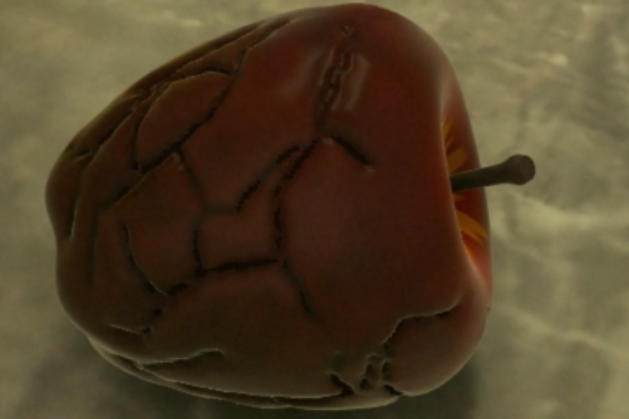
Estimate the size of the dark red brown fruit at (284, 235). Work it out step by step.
Real size ≈ 6.9 cm
Opposite edges: (120, 369), (462, 92)
Apparent size = √((462 − 120)² + (369 − 92)²) = 440 px
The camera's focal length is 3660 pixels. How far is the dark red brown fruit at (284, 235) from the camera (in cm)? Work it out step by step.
Distance from the camera = focal length × real size ÷ apparent size = 3660 × 6.9 ÷ 440 = 57.4 cm
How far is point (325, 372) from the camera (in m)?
0.559
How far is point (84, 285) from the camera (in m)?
0.565
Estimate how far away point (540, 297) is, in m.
0.609
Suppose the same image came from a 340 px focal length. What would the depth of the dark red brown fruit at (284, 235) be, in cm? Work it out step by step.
Distance from the camera = focal length × real size ÷ apparent size = 340 × 6.9 ÷ 440 = 5.3 cm
